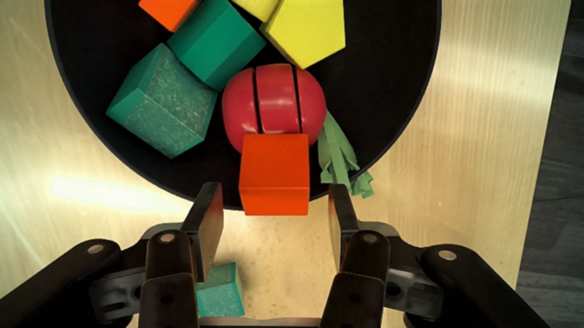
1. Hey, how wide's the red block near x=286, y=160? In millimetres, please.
32
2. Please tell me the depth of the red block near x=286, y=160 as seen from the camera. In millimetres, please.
173
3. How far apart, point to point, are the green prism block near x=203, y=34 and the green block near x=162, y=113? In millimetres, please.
45
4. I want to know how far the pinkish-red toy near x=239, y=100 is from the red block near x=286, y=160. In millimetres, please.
40
